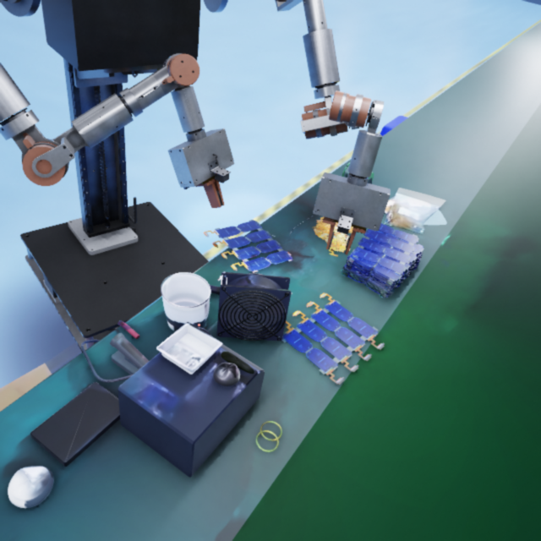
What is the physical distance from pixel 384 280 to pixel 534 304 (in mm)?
364

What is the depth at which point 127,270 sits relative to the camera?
1.545 meters

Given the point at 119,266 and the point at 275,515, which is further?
the point at 119,266

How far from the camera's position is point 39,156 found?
0.805 metres

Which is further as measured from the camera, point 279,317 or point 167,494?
point 279,317

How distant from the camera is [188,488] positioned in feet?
2.189

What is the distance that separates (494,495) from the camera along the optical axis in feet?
2.378

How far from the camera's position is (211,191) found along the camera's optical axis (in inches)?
43.09

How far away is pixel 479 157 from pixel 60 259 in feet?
4.686

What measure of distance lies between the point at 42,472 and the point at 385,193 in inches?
30.09

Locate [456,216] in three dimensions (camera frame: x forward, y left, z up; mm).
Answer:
(1346, -511, 147)

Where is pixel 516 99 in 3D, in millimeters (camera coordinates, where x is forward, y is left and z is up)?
(2269, -1135, 791)

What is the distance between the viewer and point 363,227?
1.042 m

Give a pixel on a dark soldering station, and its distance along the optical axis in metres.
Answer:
[166,404], 0.660 metres

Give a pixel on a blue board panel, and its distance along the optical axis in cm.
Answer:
(379, 237), 110.7 cm

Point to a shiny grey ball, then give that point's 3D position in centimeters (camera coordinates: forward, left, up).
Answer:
[221, 374], at (69.2, 7.0, -14.6)

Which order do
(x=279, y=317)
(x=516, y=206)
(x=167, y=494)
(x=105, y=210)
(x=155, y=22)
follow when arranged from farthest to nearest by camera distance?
(x=105, y=210) > (x=516, y=206) > (x=155, y=22) > (x=279, y=317) > (x=167, y=494)

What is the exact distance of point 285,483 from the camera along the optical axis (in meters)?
0.693

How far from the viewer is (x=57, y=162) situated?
2.684 feet

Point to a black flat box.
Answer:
(70, 441)

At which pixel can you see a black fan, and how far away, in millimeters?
(240, 301), 833 millimeters

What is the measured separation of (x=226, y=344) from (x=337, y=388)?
209mm
